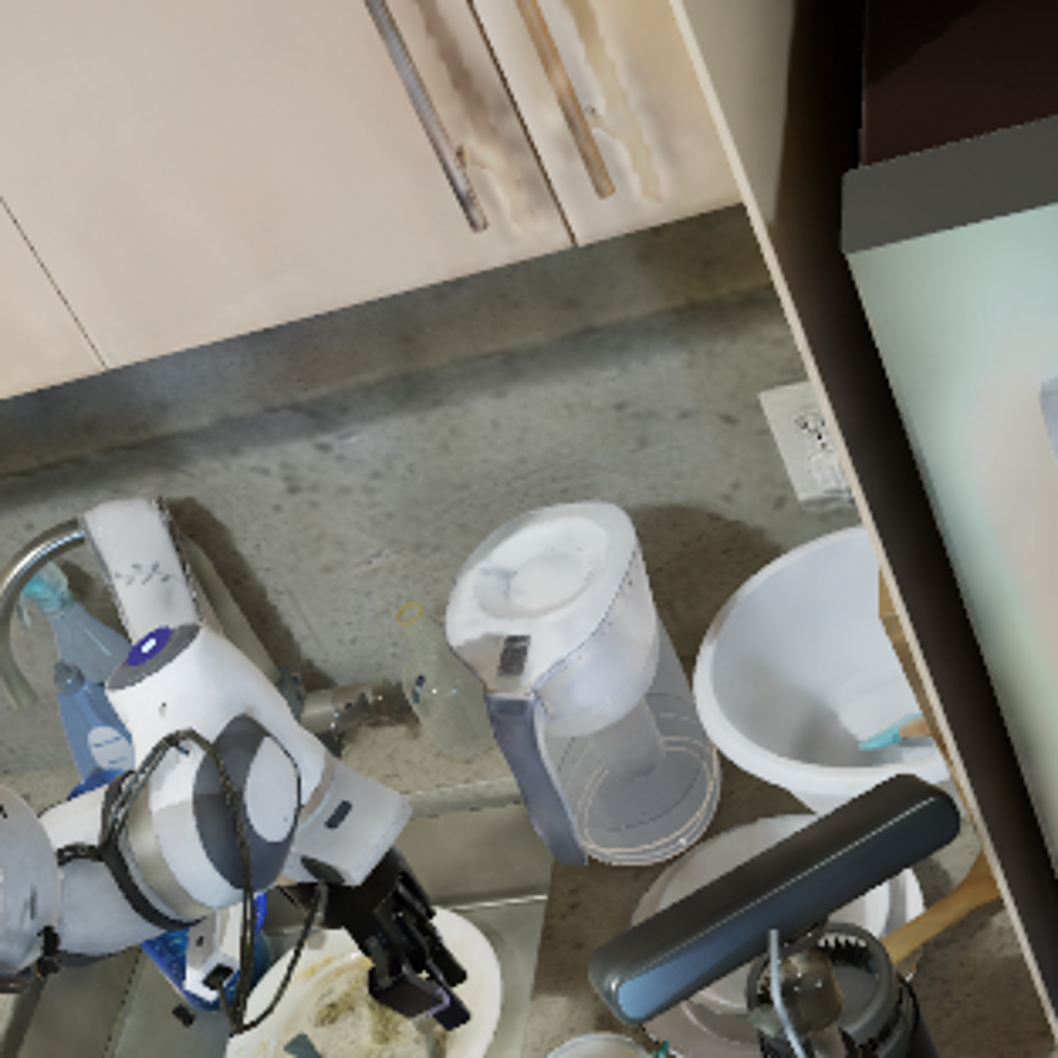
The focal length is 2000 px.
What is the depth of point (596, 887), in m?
1.63
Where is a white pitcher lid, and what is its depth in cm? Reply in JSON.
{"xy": [522, 576], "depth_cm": 156.8}
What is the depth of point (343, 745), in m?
1.90
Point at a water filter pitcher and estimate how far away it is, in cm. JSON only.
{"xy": [616, 755], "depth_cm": 154.0}
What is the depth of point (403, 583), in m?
1.80
